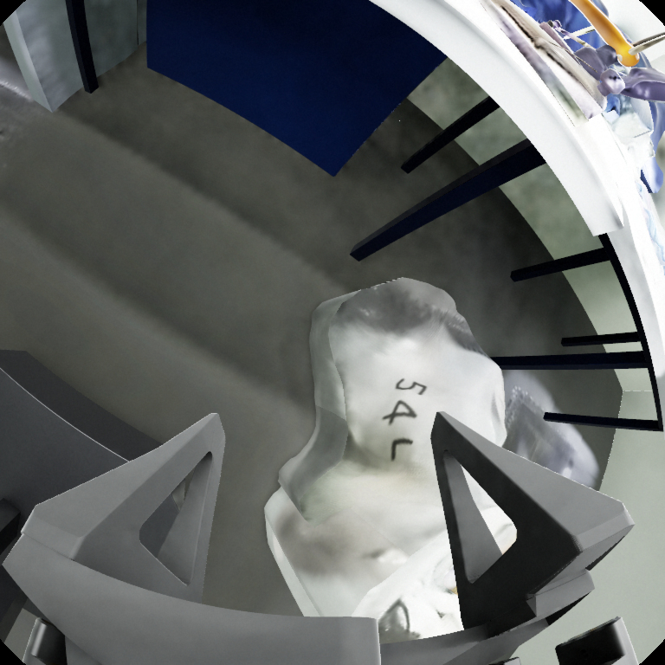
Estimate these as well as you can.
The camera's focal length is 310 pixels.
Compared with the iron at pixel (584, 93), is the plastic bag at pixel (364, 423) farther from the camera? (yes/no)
Yes.

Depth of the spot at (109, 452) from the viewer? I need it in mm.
442 mm.

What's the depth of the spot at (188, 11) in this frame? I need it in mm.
463 mm.

